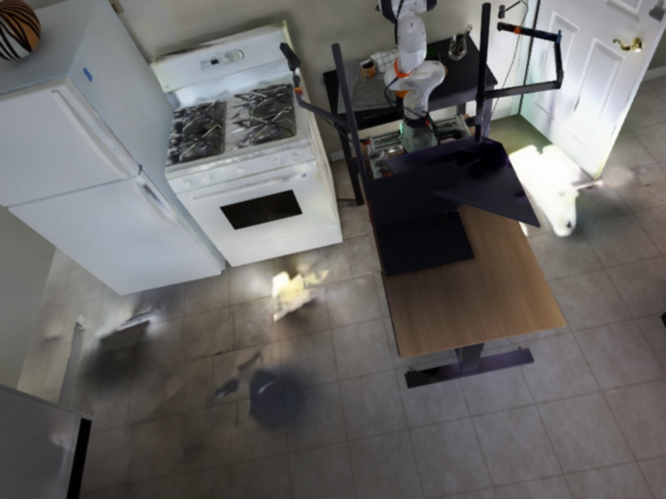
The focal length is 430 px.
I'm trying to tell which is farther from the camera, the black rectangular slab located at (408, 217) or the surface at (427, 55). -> the surface at (427, 55)
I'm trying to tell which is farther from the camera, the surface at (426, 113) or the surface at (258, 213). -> the surface at (258, 213)
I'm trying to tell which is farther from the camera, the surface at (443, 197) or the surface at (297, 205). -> the surface at (297, 205)
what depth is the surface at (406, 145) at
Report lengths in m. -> 2.12 metres
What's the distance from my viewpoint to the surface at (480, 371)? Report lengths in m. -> 2.13 metres
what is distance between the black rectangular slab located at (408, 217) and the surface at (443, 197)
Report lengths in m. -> 0.18 metres
